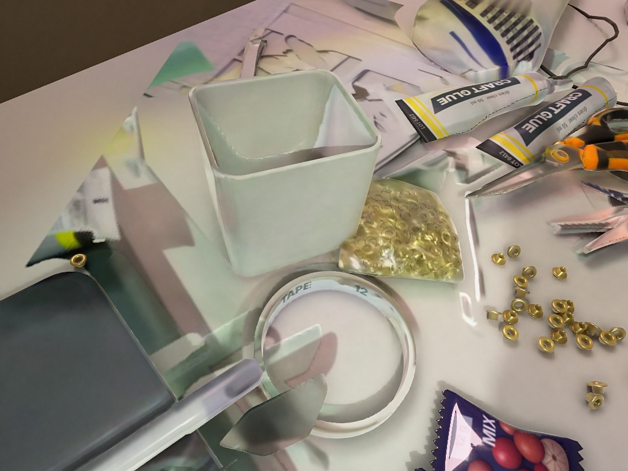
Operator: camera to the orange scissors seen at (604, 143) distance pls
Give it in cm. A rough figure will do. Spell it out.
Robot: Twenty-nine centimetres
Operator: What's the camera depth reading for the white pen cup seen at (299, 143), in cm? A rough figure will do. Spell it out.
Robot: Twenty-seven centimetres
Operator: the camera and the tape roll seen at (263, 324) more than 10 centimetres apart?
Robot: Yes
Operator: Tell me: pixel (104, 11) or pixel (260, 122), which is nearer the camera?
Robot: Pixel (260, 122)
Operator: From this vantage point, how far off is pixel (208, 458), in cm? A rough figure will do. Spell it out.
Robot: Fourteen centimetres
